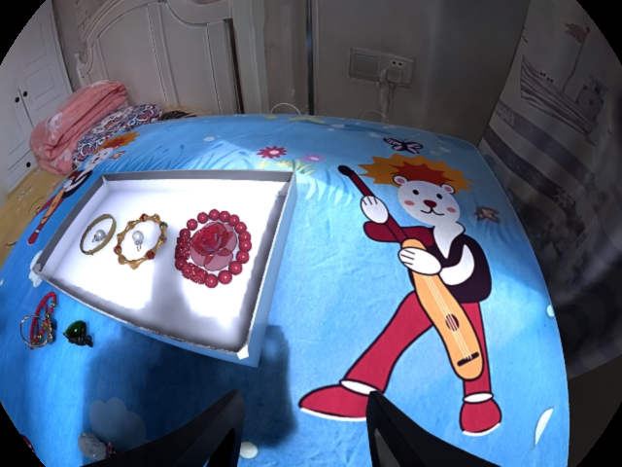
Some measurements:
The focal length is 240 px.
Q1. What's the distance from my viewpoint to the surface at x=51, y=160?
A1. ~62.0 centimetres

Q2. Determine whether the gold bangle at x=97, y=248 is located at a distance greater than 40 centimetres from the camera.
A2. No

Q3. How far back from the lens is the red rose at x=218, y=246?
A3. ~20.6 centimetres

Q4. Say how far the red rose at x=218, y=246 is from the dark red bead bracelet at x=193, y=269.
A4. ~3.2 centimetres

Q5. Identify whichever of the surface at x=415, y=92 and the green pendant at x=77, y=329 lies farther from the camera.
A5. The surface at x=415, y=92

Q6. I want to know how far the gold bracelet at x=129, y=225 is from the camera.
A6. ~22.5 centimetres

